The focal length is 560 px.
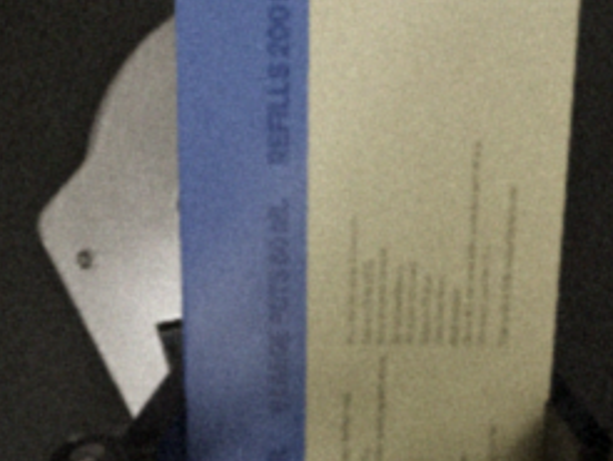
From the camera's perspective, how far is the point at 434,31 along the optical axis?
3.77 inches

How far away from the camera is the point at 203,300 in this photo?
109 millimetres

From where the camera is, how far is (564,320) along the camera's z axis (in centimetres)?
22.5

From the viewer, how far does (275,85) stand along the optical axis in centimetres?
10.0

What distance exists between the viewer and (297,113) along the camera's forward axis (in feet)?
0.33

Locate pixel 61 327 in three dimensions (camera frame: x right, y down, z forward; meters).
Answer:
(-0.102, 0.040, 0.247)

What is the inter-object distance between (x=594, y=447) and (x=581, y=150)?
151mm

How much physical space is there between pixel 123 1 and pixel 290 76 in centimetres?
14.9

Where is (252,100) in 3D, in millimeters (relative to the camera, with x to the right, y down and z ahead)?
(-9, -24, 101)

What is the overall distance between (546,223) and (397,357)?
0.125 ft

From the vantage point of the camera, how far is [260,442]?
11.4 centimetres

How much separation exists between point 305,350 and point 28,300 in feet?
0.59

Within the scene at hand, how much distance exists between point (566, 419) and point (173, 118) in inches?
6.27

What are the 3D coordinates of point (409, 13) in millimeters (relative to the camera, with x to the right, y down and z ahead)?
(19, -38, 96)

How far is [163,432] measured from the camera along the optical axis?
0.332 feet

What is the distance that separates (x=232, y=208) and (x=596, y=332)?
0.19m

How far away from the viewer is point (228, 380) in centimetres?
11.2

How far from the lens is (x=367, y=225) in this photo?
0.10 meters
